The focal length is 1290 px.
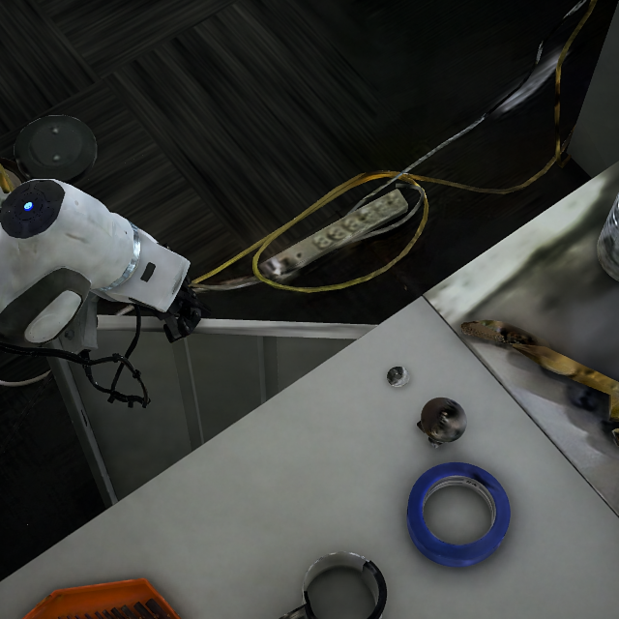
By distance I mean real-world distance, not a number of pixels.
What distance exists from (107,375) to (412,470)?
492 millimetres

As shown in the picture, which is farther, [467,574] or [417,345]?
[417,345]

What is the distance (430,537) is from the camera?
137.3 centimetres

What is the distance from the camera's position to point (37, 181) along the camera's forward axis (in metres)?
1.306

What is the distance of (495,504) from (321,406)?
8.84 inches

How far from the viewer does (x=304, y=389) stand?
1477mm

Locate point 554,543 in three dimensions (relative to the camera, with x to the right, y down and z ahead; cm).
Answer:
(26.5, 25.3, 140.1)

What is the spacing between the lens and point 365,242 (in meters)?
2.785

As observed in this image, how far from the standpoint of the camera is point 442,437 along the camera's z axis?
1.397 metres

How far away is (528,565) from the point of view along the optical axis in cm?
138.9

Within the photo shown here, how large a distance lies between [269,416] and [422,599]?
26.4 cm

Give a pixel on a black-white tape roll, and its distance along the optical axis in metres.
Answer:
(356,561), 1.350 metres

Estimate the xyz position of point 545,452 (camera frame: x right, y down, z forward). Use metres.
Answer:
(0.263, 0.160, 1.448)

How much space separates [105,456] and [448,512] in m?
0.756

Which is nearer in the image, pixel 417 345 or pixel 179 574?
pixel 179 574

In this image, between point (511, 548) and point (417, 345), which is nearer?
point (511, 548)

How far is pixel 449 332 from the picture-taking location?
4.965 feet

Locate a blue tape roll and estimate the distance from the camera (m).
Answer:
(473,553), 1.365 m

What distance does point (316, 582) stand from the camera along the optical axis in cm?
137.6
